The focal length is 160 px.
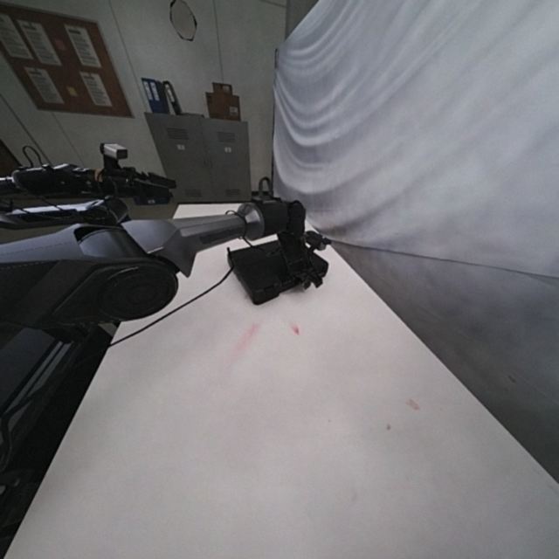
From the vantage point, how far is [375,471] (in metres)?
0.234

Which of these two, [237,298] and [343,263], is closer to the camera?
[237,298]

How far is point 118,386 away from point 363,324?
0.528 meters

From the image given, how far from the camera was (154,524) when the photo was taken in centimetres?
19.3

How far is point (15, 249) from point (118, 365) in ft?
0.986

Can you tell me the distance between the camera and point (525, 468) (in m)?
0.245

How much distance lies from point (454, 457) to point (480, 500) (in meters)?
0.040

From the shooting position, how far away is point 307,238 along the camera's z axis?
0.411m

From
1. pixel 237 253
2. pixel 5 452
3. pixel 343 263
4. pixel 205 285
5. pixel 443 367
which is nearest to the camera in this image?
pixel 5 452

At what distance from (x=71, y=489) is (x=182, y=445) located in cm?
12.9

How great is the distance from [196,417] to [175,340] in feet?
0.523

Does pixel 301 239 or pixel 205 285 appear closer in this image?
pixel 301 239

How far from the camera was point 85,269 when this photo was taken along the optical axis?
11.3cm

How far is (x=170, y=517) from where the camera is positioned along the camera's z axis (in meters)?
0.197

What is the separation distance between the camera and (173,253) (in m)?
0.154

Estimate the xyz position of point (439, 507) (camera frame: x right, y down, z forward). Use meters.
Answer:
(0.212, 0.301, 0.214)

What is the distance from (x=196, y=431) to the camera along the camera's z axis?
25.4cm

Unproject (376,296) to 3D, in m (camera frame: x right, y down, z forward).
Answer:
(0.296, 0.052, 0.496)

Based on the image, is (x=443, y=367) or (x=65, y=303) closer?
(x=65, y=303)

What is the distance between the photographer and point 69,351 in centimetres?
36.2

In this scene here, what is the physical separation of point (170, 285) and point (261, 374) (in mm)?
252

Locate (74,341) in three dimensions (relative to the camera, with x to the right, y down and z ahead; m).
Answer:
(-0.466, 0.140, 0.368)

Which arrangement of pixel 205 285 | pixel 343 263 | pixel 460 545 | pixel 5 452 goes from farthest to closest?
pixel 343 263 > pixel 205 285 > pixel 460 545 > pixel 5 452
